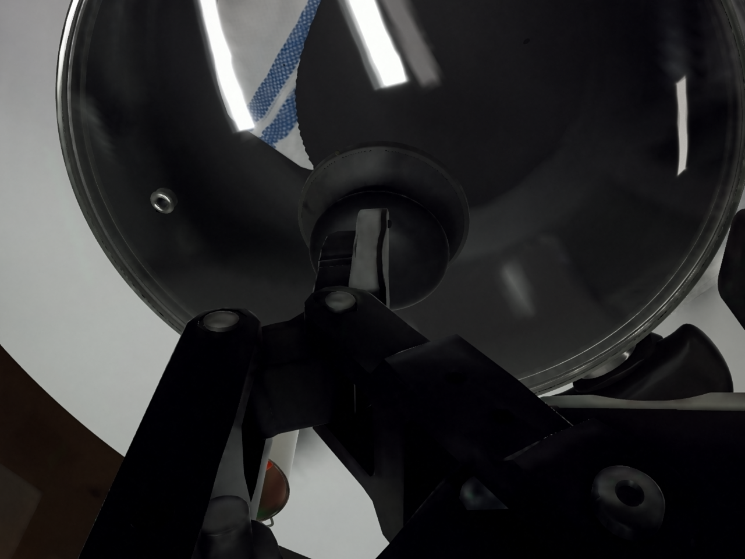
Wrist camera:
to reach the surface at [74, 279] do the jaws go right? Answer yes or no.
no
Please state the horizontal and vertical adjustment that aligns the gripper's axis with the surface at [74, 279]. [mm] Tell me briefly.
Shift 236mm to the left and 156mm down.
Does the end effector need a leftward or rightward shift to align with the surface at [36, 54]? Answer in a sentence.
Relative to the end effector, the surface at [36, 54] falls on the left.
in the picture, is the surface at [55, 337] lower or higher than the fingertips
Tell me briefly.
The surface at [55, 337] is lower in the picture.
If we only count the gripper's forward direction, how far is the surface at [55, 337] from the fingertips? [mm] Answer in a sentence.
Projected onto the approach axis, the distance from the fingertips to the surface at [55, 337] comes to 254mm.
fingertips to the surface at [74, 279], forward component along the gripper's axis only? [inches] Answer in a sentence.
Counting only the direction the gripper points, the surface at [74, 279] is ahead of the jaw tips by 9.6in.
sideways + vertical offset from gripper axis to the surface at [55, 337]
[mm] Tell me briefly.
You'd move 264mm to the left and 208mm down.
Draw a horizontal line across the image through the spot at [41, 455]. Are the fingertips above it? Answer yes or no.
Yes.
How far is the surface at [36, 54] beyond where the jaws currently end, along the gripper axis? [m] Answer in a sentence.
Moving straight along its axis, the tool tip reaches the level of the surface at [36, 54] after 0.219m.
